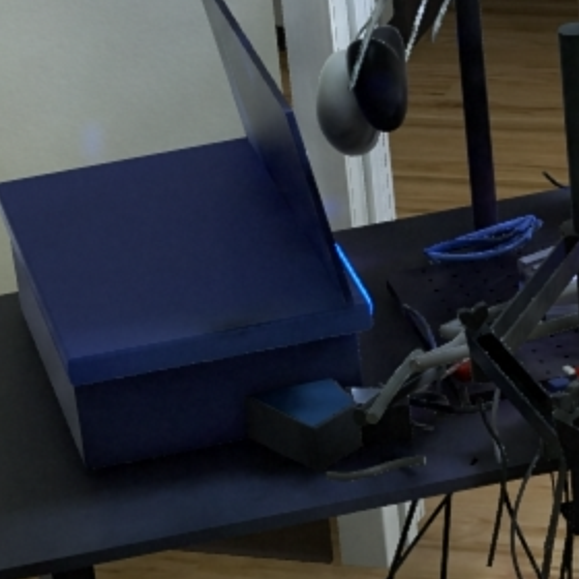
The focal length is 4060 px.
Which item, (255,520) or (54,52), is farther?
(54,52)

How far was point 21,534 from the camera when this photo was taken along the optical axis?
12.266 feet

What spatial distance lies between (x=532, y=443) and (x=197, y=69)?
1229 millimetres

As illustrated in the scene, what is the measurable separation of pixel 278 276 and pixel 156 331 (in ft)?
0.497

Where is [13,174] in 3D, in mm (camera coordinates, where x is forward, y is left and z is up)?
(5063, 344, 143)

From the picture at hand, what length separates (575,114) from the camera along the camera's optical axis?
3.656 meters

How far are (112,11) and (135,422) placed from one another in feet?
3.865

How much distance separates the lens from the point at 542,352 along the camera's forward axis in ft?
12.938

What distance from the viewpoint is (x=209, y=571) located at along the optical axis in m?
5.148

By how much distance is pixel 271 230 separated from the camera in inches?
155.59

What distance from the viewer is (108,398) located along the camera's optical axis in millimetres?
3815

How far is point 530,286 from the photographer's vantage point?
3632mm

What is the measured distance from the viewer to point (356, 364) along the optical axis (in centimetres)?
386.0

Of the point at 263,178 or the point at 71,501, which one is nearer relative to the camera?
the point at 71,501

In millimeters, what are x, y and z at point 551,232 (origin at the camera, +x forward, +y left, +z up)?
(4229, -272, 59)

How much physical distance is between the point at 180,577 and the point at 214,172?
1.151 meters

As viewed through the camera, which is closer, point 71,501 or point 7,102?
point 71,501
